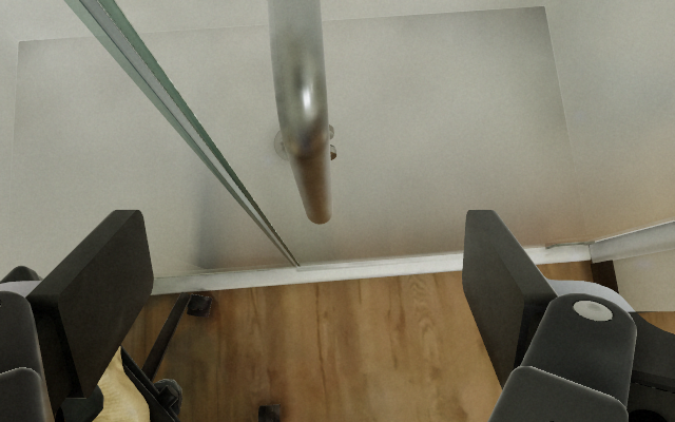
| pixel <115, 303> distance from the black chair at <168, 404> | 2.5 ft |
| more distant: the black chair at <168, 404> or pixel <195, 322> | pixel <195, 322> |
| pixel <440, 407> z-depth | 4.0 ft |
| larger camera distance pixel <333, 402> or pixel <532, 306> | pixel <333, 402> |
| depth at pixel <115, 303> | 0.3 ft |
| Euclidean pixel <195, 322>–pixel <440, 407> | 2.2 ft |
